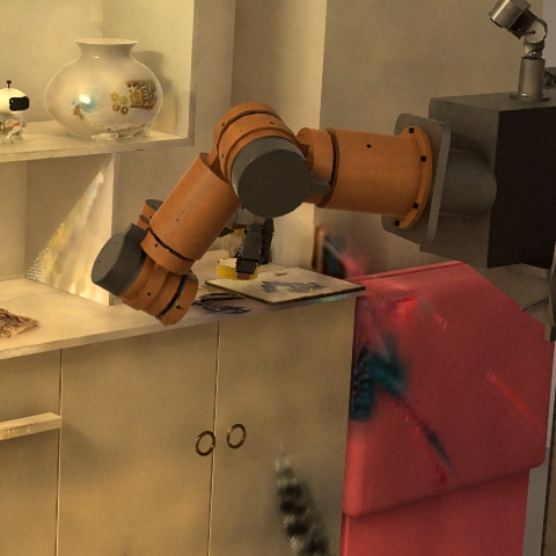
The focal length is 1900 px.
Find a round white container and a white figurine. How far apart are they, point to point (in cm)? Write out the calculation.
Round white container: at (102, 109), depth ≈ 352.6 cm
White figurine: at (6, 125), depth ≈ 346.7 cm
Gap in the image plane ≈ 17.5 cm
Depth gap = 352.6 - 346.7 = 5.9 cm
Straight-line distance = sqrt(gap in the image plane^2 + depth gap^2) = sqrt(17.5^2 + 5.9^2) = 18.5 cm
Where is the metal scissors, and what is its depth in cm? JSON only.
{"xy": [209, 307], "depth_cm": 362.2}
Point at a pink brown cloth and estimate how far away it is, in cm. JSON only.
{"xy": [12, 326], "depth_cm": 340.0}
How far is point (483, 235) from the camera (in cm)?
315.5
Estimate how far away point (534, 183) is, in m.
3.192
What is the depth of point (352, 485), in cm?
398.2
